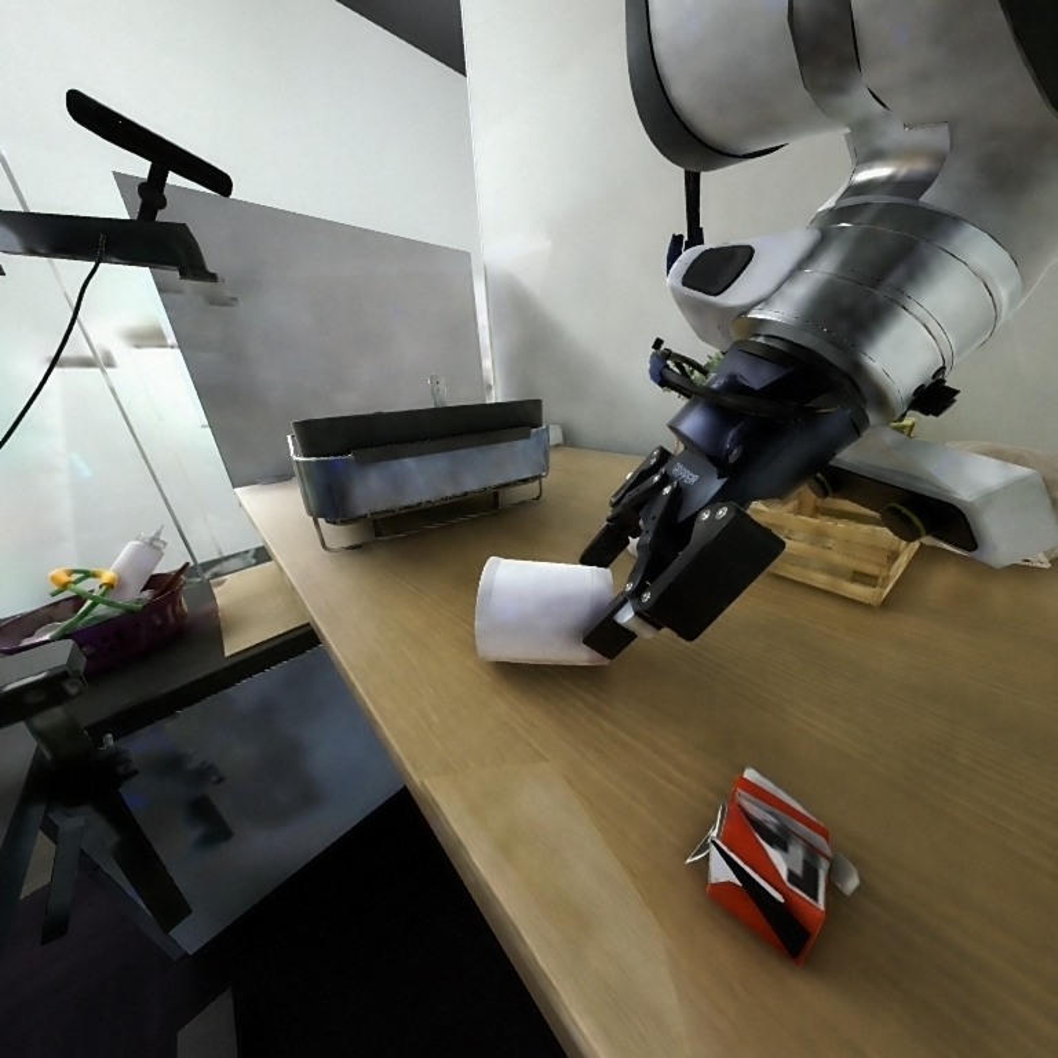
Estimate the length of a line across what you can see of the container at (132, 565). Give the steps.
True size ≈ 17.9 cm
Edge pixels: (78, 569), (120, 668)
Apparent size = √((120 − 78)² + (668 − 569)²) = 108 px
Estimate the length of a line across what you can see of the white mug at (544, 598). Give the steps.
True size ≈ 6.4 cm
Edge pixels: (541, 663), (546, 562)
Apparent size = √((546 − 541)² + (663 − 562)²) = 101 px
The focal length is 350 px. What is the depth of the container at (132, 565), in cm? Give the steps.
Distance from the camera = focal length × true size ÷ apparent size = 350 × 17.9 ÷ 108 = 58.0 cm
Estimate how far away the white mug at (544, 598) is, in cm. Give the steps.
Distance from the camera = focal length × true size ÷ apparent size = 350 × 6.4 ÷ 101 = 22.2 cm
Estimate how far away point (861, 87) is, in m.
0.110
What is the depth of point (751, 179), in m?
0.583
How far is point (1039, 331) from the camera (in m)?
0.437
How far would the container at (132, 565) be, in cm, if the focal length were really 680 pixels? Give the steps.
Distance from the camera = focal length × true size ÷ apparent size = 680 × 17.9 ÷ 108 = 112.7 cm
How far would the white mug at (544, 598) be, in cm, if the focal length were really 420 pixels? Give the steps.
Distance from the camera = focal length × true size ÷ apparent size = 420 × 6.4 ÷ 101 = 26.6 cm
